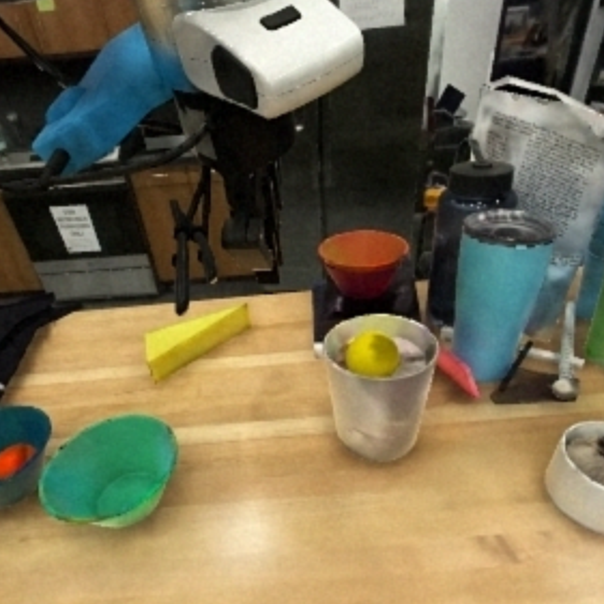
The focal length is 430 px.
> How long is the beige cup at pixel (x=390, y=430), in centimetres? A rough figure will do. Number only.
15
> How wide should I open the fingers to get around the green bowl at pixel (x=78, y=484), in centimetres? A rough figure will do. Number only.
11
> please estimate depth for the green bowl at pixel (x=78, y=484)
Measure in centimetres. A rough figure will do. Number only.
41
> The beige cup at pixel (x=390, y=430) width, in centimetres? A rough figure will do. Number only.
9
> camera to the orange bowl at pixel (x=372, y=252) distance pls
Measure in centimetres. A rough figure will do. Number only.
63
